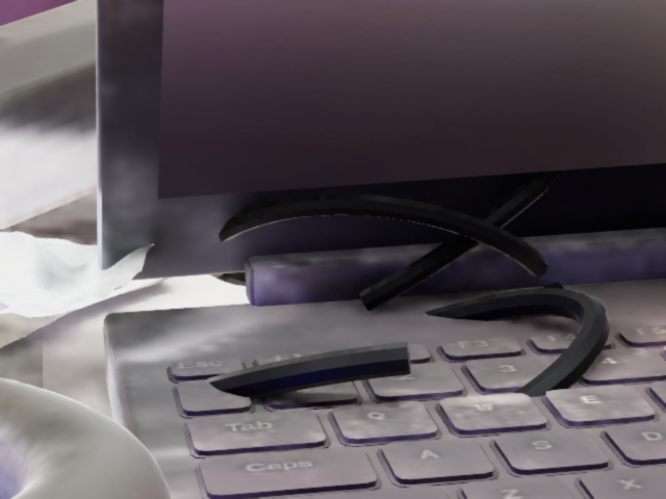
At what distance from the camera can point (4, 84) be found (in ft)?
1.57

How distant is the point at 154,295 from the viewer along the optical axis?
469 mm

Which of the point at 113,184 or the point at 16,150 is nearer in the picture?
the point at 113,184

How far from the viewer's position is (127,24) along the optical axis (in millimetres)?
354

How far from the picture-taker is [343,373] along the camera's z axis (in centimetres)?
34.4

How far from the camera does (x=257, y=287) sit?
1.342 ft

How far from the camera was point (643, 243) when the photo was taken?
1.381 ft

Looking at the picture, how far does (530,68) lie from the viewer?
0.38m

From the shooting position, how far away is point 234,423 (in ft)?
1.13

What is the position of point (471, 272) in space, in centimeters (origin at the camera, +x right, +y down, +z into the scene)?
(2.9, 0.5, 41.6)

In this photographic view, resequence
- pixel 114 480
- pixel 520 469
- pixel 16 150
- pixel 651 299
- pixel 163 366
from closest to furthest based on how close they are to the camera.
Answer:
pixel 114 480
pixel 520 469
pixel 163 366
pixel 651 299
pixel 16 150

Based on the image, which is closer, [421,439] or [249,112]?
[421,439]

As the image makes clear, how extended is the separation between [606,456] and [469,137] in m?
0.09

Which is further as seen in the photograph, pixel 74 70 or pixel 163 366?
pixel 74 70

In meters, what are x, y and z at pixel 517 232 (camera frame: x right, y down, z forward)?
(0.039, -0.004, 0.424)

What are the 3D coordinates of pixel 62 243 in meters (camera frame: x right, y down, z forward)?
(-0.057, -0.001, 0.428)

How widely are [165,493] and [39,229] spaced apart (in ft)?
0.95

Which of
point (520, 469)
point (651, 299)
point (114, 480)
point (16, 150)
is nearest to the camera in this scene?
point (114, 480)

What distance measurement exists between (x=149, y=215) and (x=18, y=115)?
85mm

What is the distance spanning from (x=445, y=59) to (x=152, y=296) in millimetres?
122

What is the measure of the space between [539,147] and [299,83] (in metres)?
0.06

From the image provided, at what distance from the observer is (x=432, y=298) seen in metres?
0.41

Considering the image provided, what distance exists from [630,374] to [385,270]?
0.222 ft
